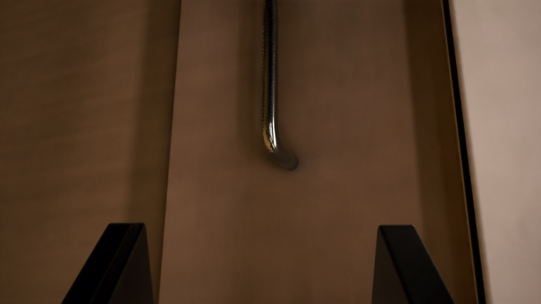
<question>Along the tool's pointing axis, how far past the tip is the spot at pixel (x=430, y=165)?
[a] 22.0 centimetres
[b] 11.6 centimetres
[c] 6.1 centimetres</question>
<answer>b</answer>
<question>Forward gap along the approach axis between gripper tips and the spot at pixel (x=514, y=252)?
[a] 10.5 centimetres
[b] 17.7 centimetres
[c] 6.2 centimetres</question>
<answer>c</answer>
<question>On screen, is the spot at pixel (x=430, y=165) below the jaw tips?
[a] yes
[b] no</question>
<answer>b</answer>
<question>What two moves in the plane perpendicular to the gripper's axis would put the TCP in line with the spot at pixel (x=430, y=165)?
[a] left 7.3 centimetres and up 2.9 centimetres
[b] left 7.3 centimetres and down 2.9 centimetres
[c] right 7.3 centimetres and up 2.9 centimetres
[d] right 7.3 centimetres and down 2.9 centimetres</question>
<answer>d</answer>
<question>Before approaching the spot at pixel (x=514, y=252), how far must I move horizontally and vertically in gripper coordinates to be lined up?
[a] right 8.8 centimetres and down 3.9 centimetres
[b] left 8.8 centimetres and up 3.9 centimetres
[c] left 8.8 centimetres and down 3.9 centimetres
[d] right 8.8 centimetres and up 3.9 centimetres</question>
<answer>a</answer>
